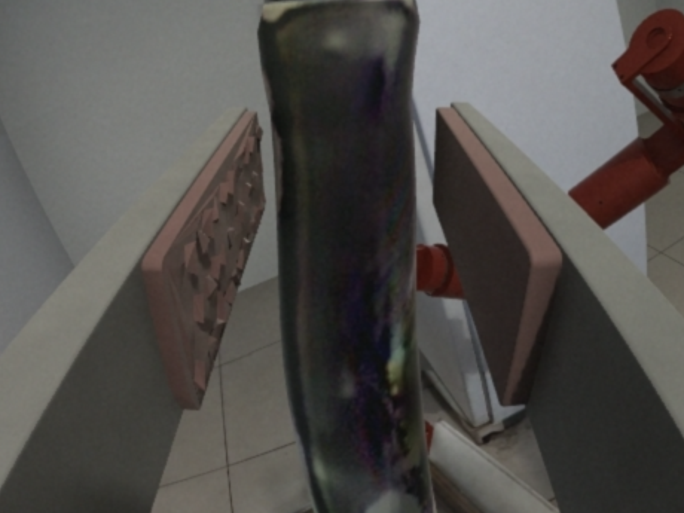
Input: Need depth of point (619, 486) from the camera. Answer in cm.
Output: 3.1
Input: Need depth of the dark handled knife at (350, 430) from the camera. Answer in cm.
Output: 10.1
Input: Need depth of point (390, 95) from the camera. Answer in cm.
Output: 8.3
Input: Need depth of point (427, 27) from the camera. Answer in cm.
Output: 97.4
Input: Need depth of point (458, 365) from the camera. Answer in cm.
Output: 135.5
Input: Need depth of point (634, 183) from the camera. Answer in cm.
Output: 50.3
